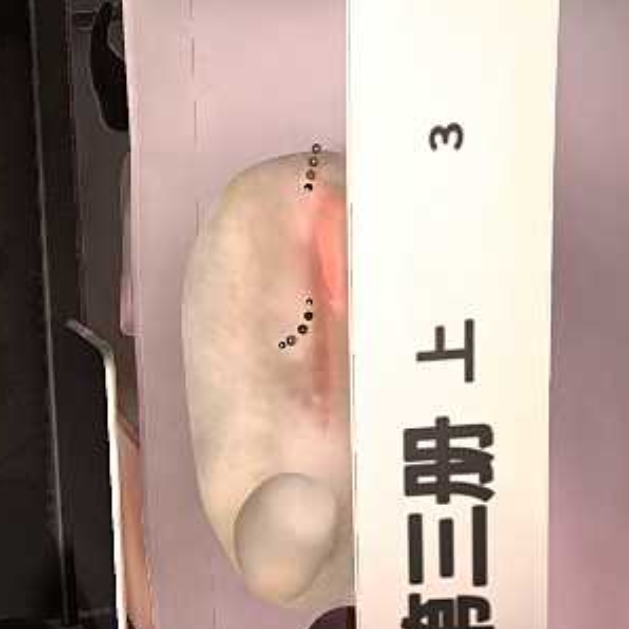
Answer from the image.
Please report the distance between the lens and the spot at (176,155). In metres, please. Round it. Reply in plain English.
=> About 0.22 m from the camera.
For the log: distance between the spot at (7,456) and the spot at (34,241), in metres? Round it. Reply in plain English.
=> Around 0.08 m.
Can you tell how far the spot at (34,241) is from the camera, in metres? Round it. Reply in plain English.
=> Roughly 0.40 m from the viewpoint.
